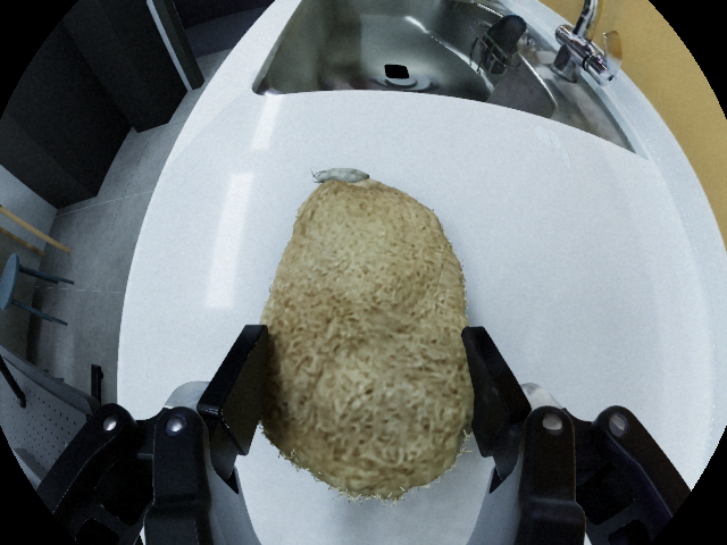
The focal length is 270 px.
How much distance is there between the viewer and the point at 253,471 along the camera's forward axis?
0.107 m

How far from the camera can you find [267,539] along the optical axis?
0.092m

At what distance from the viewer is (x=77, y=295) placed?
0.963m

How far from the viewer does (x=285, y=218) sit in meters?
0.152

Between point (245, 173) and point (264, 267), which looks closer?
point (264, 267)

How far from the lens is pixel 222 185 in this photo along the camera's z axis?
0.160 metres

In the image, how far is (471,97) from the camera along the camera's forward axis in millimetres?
505

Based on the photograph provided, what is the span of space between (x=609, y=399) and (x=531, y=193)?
159mm

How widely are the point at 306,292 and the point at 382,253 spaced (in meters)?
0.031

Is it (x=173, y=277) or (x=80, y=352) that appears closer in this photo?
(x=173, y=277)

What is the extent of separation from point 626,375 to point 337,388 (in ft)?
0.688

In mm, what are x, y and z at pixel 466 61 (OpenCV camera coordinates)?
(284, -583, 555)

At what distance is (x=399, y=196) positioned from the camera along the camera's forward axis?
0.385ft

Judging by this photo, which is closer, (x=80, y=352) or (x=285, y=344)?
(x=285, y=344)

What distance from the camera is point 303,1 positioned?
32.3 cm

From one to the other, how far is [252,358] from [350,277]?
4.2cm

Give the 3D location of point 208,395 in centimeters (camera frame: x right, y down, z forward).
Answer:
(-3.6, 2.9, 5.2)

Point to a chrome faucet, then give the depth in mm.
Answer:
(570, 59), 237 mm
